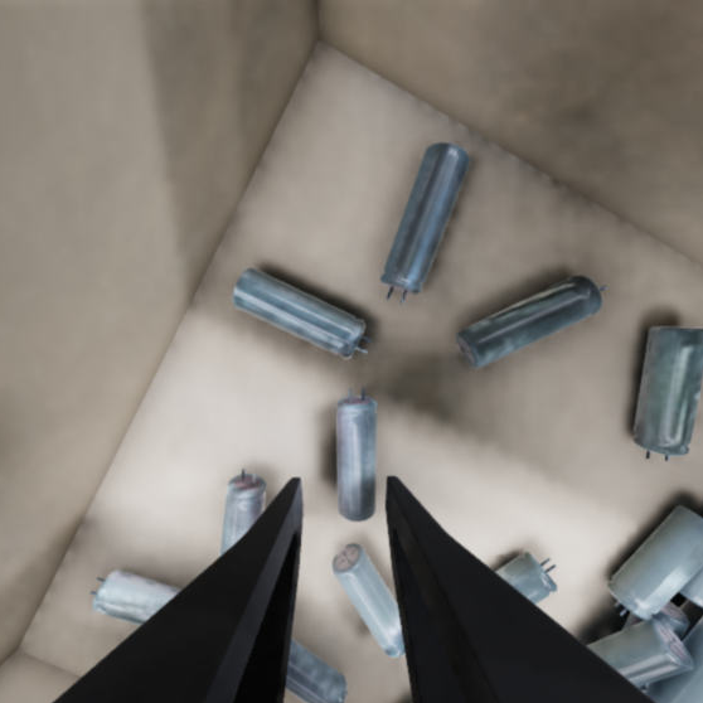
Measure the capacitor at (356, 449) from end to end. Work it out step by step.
Real span ~ 4.2 cm
Edge pixels: (356, 395), (356, 521)
Span in pixels = 521 - 395 = 126 px
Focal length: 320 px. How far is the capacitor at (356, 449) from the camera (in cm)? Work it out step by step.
Depth = focal length * real span / span in pixels = 320 * 4.2 / 126 = 10.7 cm
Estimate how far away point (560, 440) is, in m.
0.116
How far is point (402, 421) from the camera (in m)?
0.116
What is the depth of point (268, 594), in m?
0.062
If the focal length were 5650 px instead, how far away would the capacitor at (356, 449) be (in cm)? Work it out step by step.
Depth = focal length * real span / span in pixels = 5650 * 4.2 / 126 = 188.3 cm
